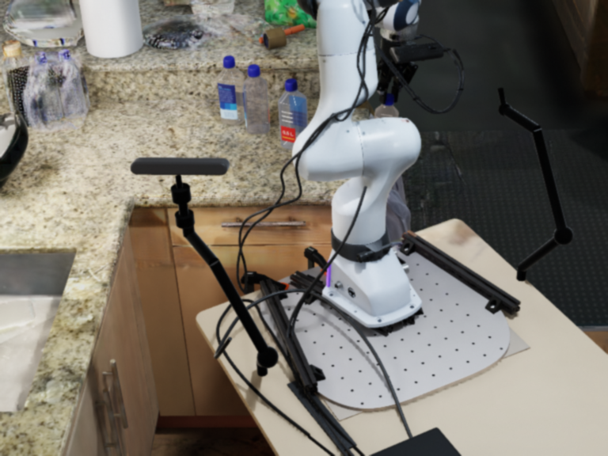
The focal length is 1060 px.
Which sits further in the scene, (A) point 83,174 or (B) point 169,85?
(B) point 169,85

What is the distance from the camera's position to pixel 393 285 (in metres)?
2.159

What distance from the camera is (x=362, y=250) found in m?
2.154

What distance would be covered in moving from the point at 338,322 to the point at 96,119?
100.3 cm

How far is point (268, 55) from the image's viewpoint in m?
2.838

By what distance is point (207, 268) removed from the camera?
266.3cm

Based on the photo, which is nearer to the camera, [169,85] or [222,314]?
[222,314]

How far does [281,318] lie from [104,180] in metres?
0.653

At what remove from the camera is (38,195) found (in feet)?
8.323

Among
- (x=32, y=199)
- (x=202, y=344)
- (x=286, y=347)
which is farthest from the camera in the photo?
(x=202, y=344)

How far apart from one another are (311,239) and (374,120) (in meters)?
0.593

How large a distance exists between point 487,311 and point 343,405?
405 millimetres

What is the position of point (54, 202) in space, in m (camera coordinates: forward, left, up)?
(2.509, 0.594, 0.061)

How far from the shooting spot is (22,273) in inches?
95.05

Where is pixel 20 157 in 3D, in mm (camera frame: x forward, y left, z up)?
(2501, 671, 168)

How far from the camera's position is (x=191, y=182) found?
2554 millimetres

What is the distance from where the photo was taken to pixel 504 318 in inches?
86.69
